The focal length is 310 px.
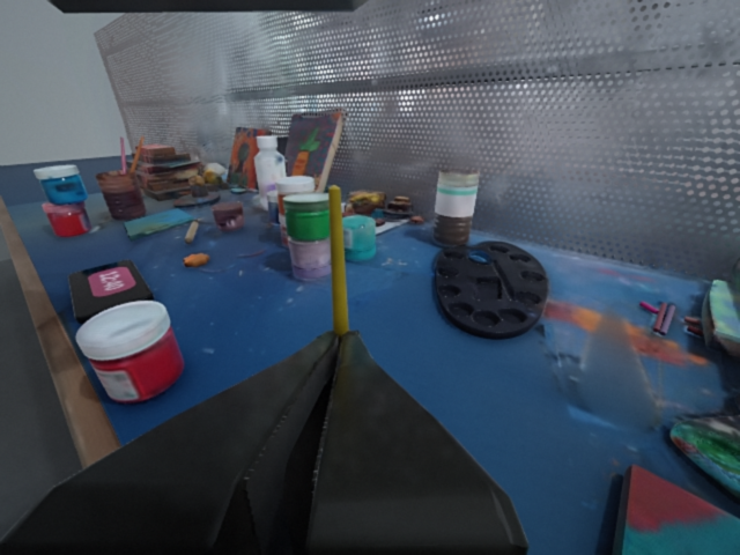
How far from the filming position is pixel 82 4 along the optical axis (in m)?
0.017

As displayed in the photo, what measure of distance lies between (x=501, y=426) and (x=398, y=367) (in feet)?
0.301

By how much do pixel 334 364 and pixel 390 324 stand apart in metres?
0.251

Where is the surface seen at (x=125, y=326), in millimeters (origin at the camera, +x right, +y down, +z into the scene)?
(-184, 37, 235)

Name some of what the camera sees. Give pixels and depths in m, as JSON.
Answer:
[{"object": "yellow handled paintbrush", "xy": [341, 288], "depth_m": 0.092}, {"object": "red paint jar", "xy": [163, 369], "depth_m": 0.248}, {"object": "black palette", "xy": [498, 291], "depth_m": 0.384}, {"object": "green paint jar", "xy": [303, 228], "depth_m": 0.390}]

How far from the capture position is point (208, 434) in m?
0.039

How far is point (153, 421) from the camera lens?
233 millimetres

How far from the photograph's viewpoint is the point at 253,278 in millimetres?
434

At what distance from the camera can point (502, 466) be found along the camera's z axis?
0.658 feet

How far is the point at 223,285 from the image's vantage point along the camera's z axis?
417 millimetres

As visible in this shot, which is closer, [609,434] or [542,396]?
[609,434]

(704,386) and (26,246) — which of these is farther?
(26,246)

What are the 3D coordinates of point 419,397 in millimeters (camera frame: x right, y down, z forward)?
(39, 96, 250)

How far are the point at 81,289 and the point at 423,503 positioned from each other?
1.685ft

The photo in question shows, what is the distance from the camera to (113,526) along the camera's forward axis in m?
0.027

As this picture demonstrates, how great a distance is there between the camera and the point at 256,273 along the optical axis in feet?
1.464

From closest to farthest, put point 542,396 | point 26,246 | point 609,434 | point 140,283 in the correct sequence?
1. point 609,434
2. point 542,396
3. point 140,283
4. point 26,246

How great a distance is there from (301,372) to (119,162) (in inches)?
77.02
